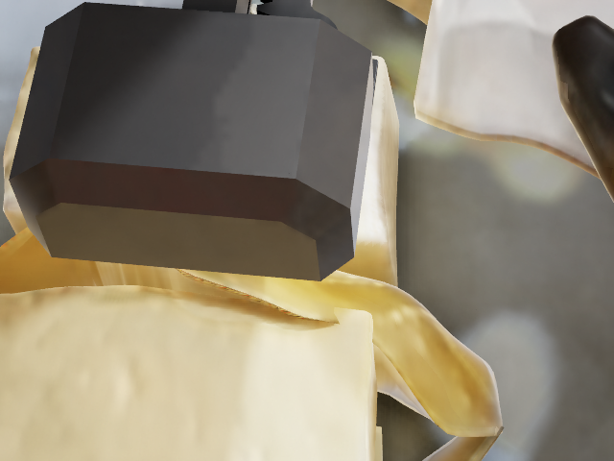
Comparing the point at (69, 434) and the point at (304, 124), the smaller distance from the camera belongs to the point at (304, 124).
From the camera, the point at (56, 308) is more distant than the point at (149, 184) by 116 mm.
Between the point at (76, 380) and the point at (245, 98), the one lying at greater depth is the point at (76, 380).
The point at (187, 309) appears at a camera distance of 425 mm.
